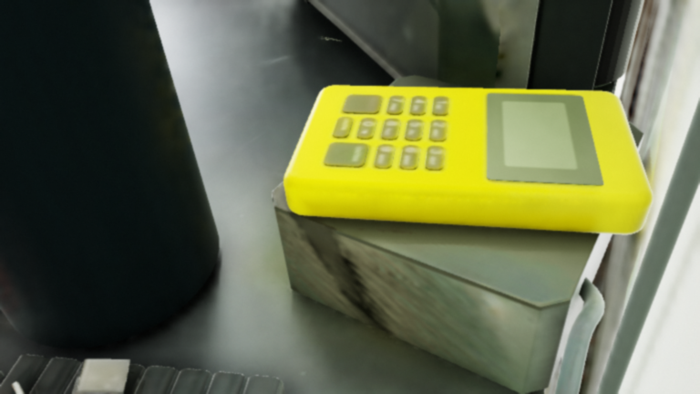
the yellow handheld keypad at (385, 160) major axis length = 10.5 centimeters
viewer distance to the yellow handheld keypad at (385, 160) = 17.8 centimeters
